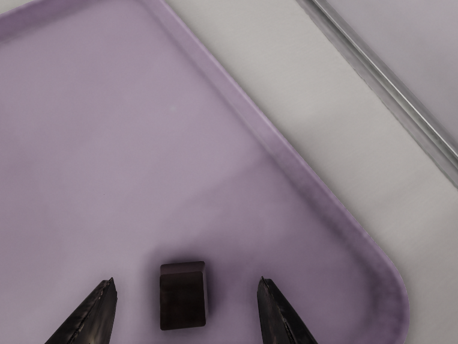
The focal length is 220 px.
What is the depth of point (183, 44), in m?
0.167
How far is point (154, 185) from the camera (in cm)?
13.7
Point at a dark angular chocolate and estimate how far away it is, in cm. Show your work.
Position in the image: (189, 302)
Endpoints: (159, 297), (207, 294)
Apparent size = √((207 - 159)² + (297 - 294)²) = 48 px
Actual size ≈ 2.4 cm
Depth = focal length × actual size / apparent size = 220 × 2.4 / 48 = 11.0 cm
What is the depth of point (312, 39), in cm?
18.0
